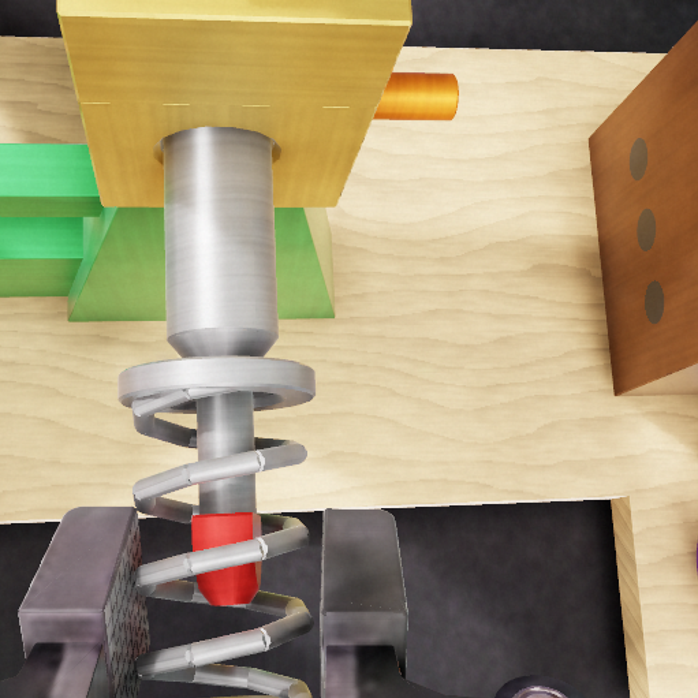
Could you estimate how far point <361, 664> is from the camera?
(A) 19.7 cm
(B) 9.1 cm
(C) 4.2 cm
-> (B) 9.1 cm
which is nearer, point <388, 477> or point <306, 191>
(A) point <306, 191>
(B) point <388, 477>
-> (A) point <306, 191>
Please tell me the depth of point <507, 55> as seen from the camera.
(A) 22.3 cm
(B) 15.3 cm
-> (A) 22.3 cm
What depth would a depth sensor at the camera report for point <521, 209>?
(A) 32.7 cm
(B) 21.6 cm
-> (B) 21.6 cm
distance from camera to point <501, 140>?
(A) 21.8 cm
(B) 32.5 cm
(C) 48.3 cm
-> (A) 21.8 cm
Please compute the straight-line distance between point <507, 55> and point <388, 477>.
(A) 6.5 cm
(B) 9.4 cm
-> (B) 9.4 cm
Where along the depth axis is point <385, 269>, counting from the camera?
(A) 20.9 cm
(B) 12.4 cm
-> (A) 20.9 cm
What distance separates point <521, 209> from point <361, 664>?
(A) 24.4 cm
(B) 72.7 cm
(C) 42.1 cm
(D) 14.1 cm
-> (D) 14.1 cm
